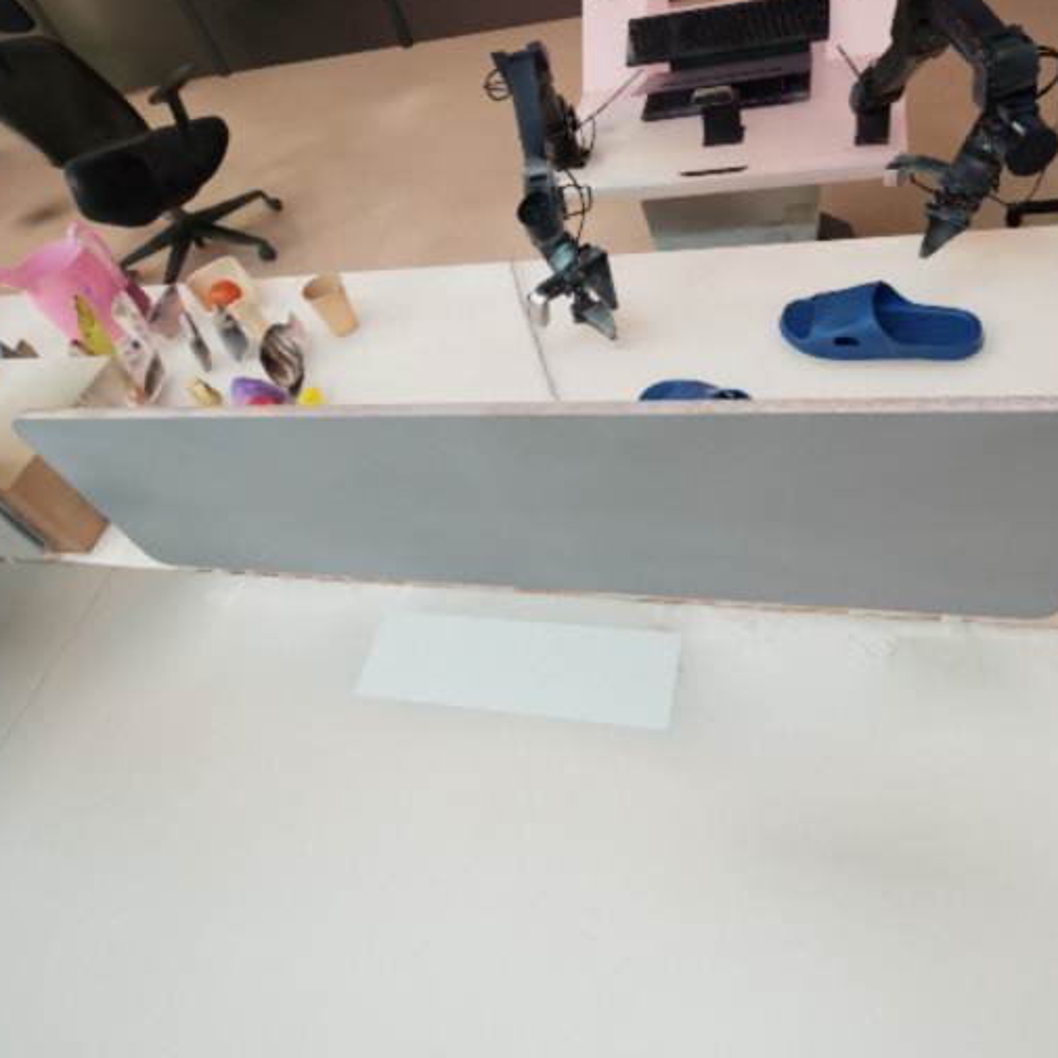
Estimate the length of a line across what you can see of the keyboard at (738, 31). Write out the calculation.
Actual size ~ 43.6 cm
Edge pixels: (626, 49), (829, 18)
Size in the image = sqrt((829 - 626)**2 + (49 - 18)**2) = 205 px
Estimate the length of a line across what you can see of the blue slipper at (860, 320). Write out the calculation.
Actual size ~ 27.5 cm
Edge pixels: (779, 320), (980, 320)
Size in the image = 980 - 779 = 201 px
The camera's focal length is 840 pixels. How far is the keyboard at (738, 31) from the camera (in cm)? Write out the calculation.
Depth = focal length * actual size / size in the image = 840 * 43.6 / 205 = 178.7 cm
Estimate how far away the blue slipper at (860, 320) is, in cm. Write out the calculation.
Depth = focal length * actual size / size in the image = 840 * 27.5 / 201 = 114.9 cm
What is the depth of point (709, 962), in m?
0.773
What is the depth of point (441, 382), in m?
1.402
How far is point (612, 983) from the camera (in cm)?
78.1
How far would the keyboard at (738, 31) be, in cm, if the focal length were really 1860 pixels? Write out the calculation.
Depth = focal length * actual size / size in the image = 1860 * 43.6 / 205 = 395.6 cm
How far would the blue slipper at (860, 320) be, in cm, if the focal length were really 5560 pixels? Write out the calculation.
Depth = focal length * actual size / size in the image = 5560 * 27.5 / 201 = 760.7 cm
